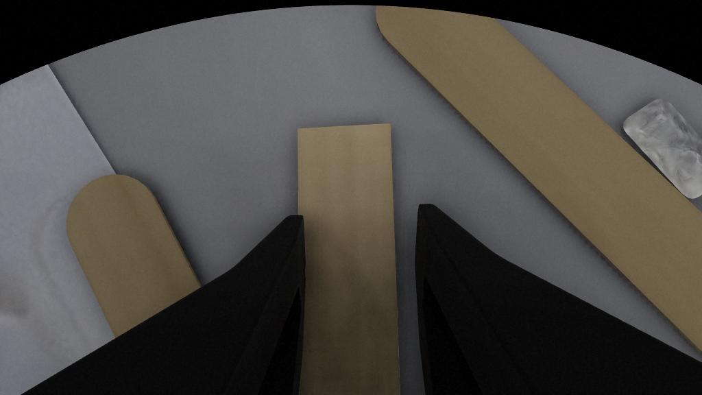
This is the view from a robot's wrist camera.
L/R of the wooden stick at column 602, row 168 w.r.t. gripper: right
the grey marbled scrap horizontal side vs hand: right
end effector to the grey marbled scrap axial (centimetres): 1.6
